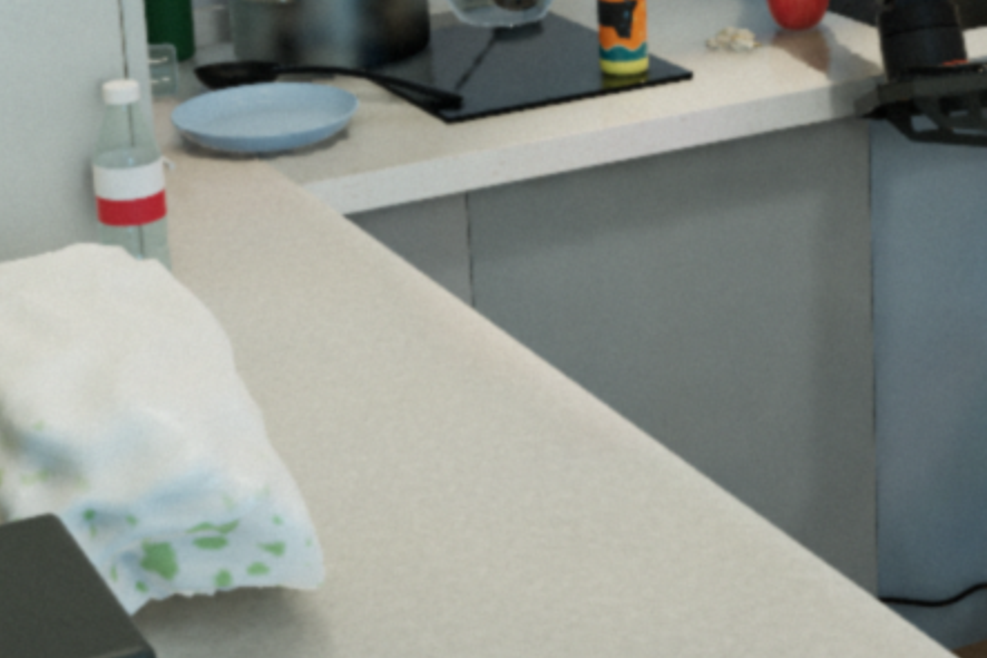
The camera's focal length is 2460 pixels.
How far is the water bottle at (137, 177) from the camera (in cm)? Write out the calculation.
True span ~ 5.9 cm
Edge pixels: (93, 181), (164, 175)
Span in the image = sqrt((164 - 93)**2 + (181 - 175)**2) = 71 px
Depth = focal length * true span / span in the image = 2460 * 5.9 / 71 = 204.4 cm
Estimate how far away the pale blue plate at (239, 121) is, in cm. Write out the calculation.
True span ~ 20.0 cm
Edge pixels: (171, 117), (352, 117)
Span in the image = 352 - 171 = 181 px
Depth = focal length * true span / span in the image = 2460 * 20.0 / 181 = 271.8 cm
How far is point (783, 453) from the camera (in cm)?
273.1
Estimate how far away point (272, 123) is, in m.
2.61
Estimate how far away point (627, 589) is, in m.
1.55
